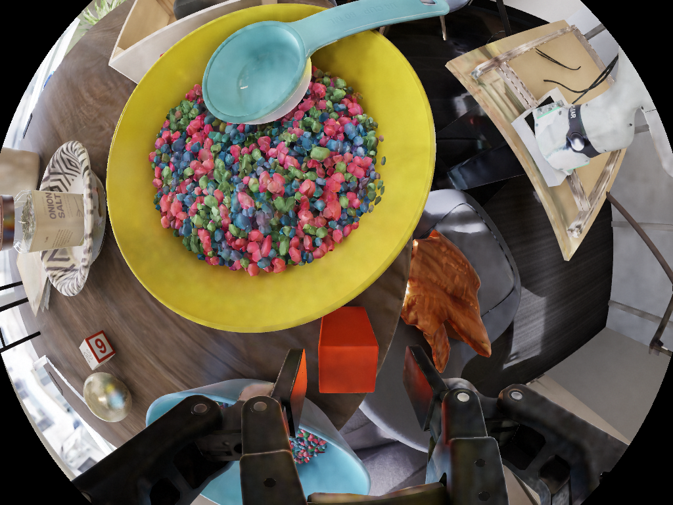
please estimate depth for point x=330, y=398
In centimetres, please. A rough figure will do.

17 cm

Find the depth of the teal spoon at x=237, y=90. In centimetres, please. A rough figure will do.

12 cm

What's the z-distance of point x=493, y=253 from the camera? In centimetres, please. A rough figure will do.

83 cm

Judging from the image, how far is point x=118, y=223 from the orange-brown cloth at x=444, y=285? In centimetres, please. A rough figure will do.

75 cm

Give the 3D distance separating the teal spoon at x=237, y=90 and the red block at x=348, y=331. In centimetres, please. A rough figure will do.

16 cm

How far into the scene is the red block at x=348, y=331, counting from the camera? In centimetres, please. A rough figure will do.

12 cm

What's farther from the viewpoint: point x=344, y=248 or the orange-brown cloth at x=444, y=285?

the orange-brown cloth at x=444, y=285

